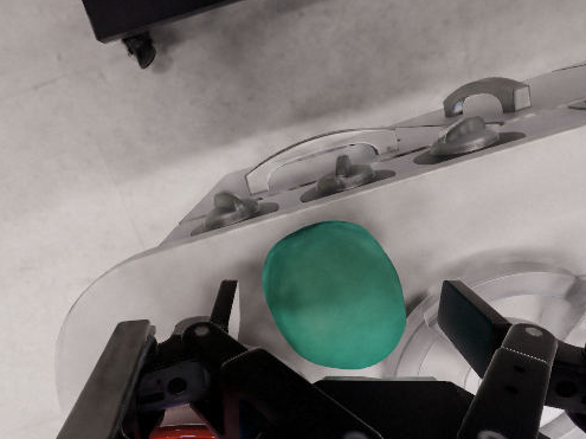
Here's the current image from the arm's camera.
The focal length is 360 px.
Input: the green plushie at (x=345, y=317), width
[cm] Round it. Digits only.
Output: 5
Input: For my depth test, please say which of the toy oven knob at (x=455, y=140) and the green plushie at (x=345, y=317) is the farther object.
Output: toy oven knob
Input: Checking: how far is the toy oven knob at (x=455, y=140) from the green plushie at (x=345, y=317) (cm)? Round it. Digits only.
Output: 14
